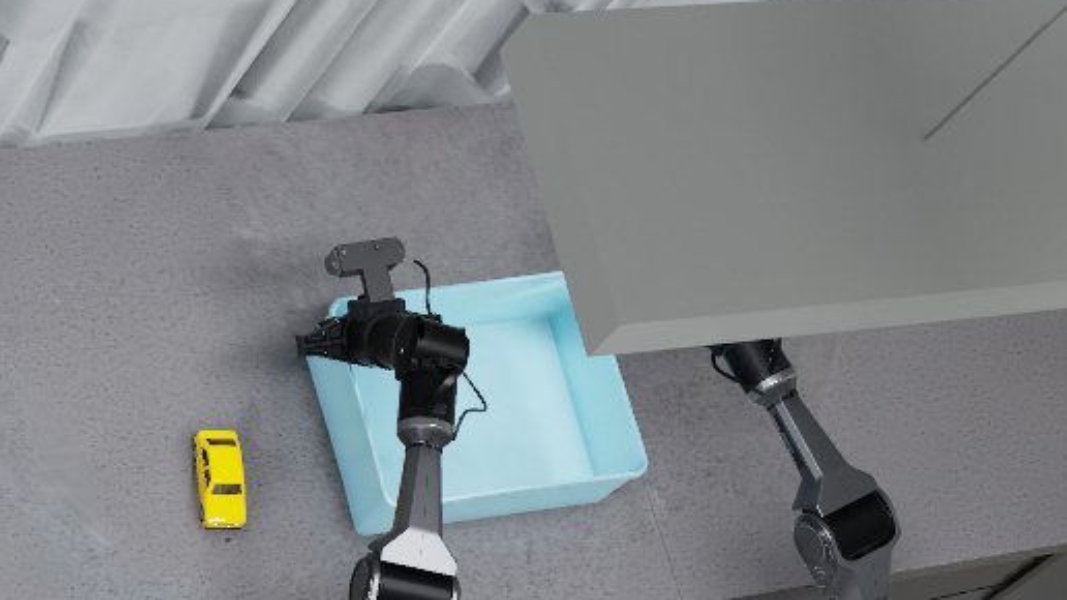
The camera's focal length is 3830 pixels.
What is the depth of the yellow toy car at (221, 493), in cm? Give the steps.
Actual size: about 10.6 cm
Endpoints: (214, 430), (225, 529)
Size in the image = sqrt((225 - 214)^2 + (529 - 430)^2) = 100 px
Distance = focal length * actual size / size in the image = 3830 * 10.6 / 100 = 406.0 cm
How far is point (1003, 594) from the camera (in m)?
4.79
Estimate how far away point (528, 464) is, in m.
4.17
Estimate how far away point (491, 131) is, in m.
4.35
